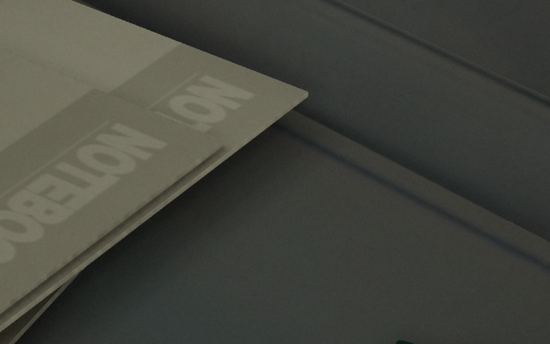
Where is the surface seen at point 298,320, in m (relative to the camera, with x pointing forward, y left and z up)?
(0.780, -0.008, -0.051)

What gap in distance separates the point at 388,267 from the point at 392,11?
0.327 ft

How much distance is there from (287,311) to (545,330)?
0.09 meters

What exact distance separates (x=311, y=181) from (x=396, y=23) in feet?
0.22

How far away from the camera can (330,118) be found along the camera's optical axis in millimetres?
889

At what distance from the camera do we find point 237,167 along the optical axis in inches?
33.76

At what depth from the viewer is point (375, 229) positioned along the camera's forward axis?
826 mm

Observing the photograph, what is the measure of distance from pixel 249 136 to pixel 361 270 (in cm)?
7.0

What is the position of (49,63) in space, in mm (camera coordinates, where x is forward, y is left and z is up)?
(874, 87, 42)

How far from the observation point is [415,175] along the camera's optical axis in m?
0.86

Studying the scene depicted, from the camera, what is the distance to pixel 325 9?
2.839 feet

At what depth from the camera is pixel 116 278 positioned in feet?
2.61

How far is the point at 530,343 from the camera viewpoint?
0.77 metres

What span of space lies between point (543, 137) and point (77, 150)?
0.17m

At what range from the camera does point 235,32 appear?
90.8 cm

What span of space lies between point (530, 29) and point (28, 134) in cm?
18.6

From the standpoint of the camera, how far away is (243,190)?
0.84 meters

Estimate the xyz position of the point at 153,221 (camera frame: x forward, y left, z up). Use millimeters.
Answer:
(826, 45, -18)
